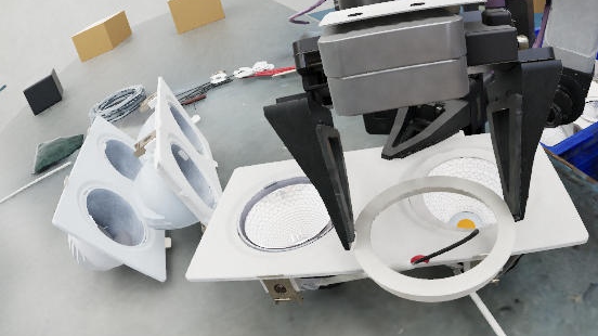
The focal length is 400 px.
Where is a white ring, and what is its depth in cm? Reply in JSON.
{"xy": [431, 182], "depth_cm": 23.0}
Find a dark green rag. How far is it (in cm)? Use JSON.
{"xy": [59, 151], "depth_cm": 73.2}
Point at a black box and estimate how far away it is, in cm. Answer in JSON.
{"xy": [42, 99], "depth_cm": 112.9}
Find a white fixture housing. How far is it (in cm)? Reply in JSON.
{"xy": [182, 162], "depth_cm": 43.3}
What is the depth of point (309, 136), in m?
0.174
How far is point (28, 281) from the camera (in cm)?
41.6
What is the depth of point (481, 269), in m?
0.174
